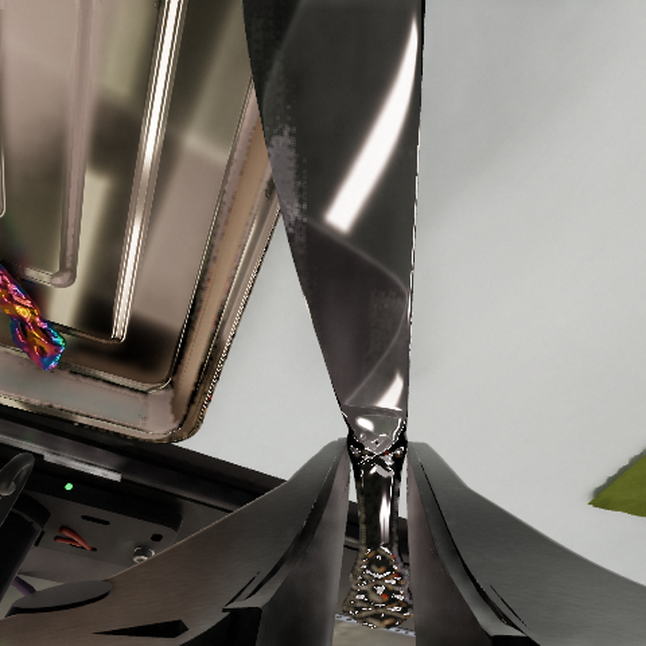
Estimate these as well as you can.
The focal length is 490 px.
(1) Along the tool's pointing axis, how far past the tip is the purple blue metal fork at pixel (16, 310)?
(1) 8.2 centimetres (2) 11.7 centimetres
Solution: (1) 8.2 centimetres
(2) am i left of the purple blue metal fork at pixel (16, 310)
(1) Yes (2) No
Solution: (2) No
